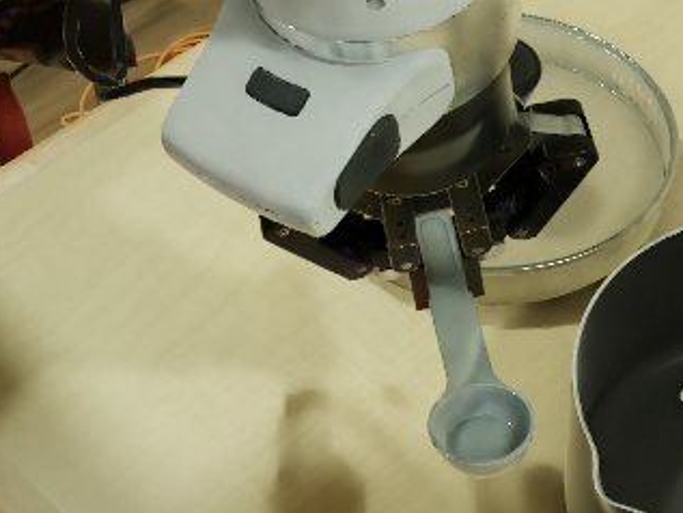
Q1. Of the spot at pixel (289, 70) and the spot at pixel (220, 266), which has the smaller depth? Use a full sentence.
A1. In the depth comparison of the spot at pixel (289, 70) and the spot at pixel (220, 266), the closer one is the spot at pixel (289, 70).

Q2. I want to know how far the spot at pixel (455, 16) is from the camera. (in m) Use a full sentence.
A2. The estimated depth of the spot at pixel (455, 16) from the camera is 0.498 m.

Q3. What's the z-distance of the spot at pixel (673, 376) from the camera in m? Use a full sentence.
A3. The estimated depth of the spot at pixel (673, 376) from the camera is 0.826 m.

